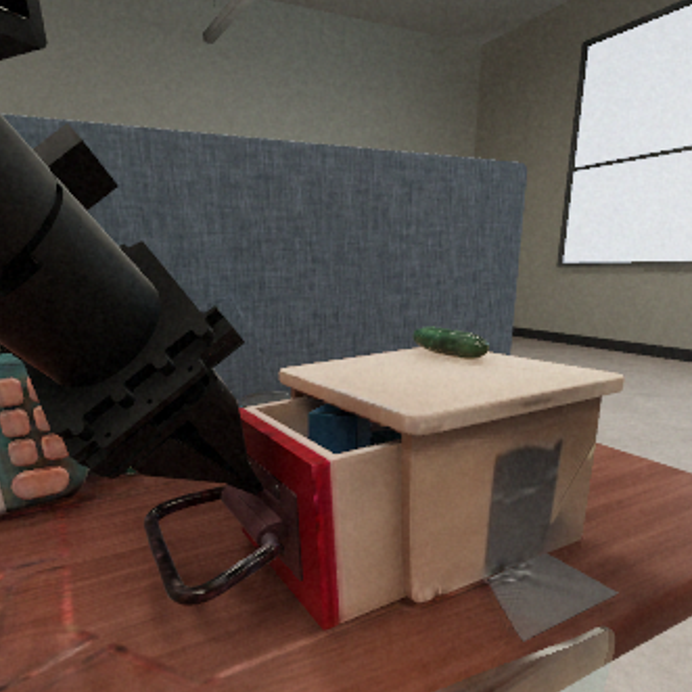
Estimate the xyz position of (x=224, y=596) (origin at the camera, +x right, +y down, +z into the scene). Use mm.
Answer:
(-67, 139, 254)

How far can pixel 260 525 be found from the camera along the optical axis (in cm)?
23.8

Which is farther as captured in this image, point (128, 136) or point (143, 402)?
point (128, 136)

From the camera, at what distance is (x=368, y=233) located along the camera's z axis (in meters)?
0.614

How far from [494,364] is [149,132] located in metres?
0.372

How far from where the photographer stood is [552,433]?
0.280 metres

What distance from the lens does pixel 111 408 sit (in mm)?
192

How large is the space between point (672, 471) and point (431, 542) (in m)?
0.289

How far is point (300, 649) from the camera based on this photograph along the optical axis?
21.6 centimetres

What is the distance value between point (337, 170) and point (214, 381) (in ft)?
1.419

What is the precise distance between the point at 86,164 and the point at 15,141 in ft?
0.316

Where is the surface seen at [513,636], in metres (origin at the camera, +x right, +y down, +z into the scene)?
(0.080, 0.142, 0.226)

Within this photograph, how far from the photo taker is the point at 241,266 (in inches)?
21.31

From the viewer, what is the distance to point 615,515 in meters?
0.347

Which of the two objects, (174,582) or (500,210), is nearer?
(174,582)

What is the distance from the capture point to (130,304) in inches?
7.54

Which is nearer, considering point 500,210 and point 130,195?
point 130,195
